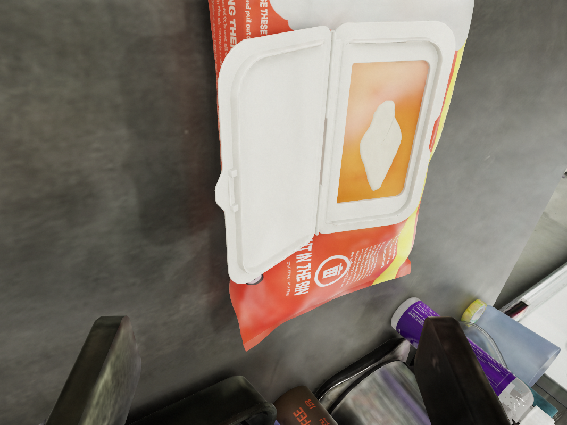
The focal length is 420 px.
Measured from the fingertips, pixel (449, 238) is 0.419 m away.
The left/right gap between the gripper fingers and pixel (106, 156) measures 0.079 m left.
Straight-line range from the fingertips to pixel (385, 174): 0.137 m.
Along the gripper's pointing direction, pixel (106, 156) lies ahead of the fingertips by 0.097 m.
